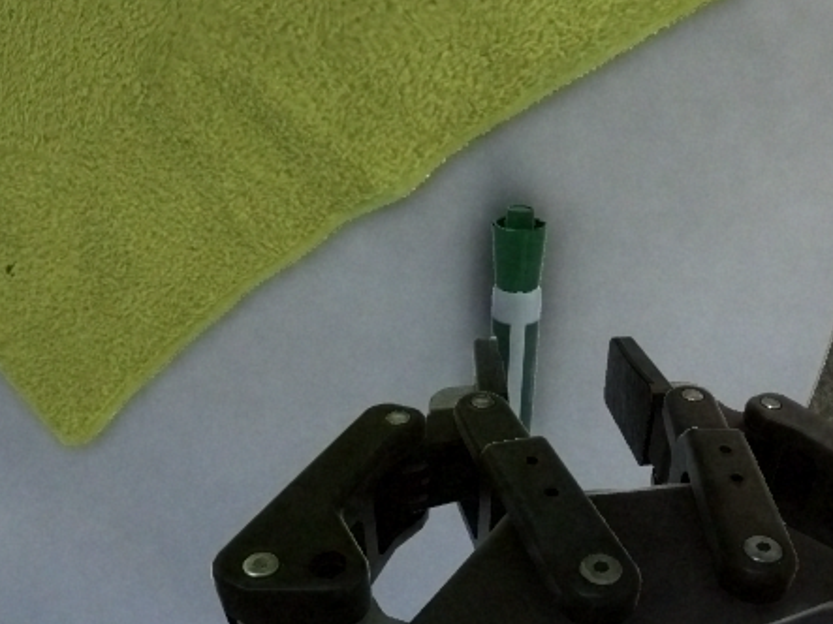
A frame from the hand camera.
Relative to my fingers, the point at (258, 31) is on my left.
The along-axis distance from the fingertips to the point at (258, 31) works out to 1.7 in.
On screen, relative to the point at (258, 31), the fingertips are lower.
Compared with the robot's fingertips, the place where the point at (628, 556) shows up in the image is lower.
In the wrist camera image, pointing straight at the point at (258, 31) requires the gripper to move up.
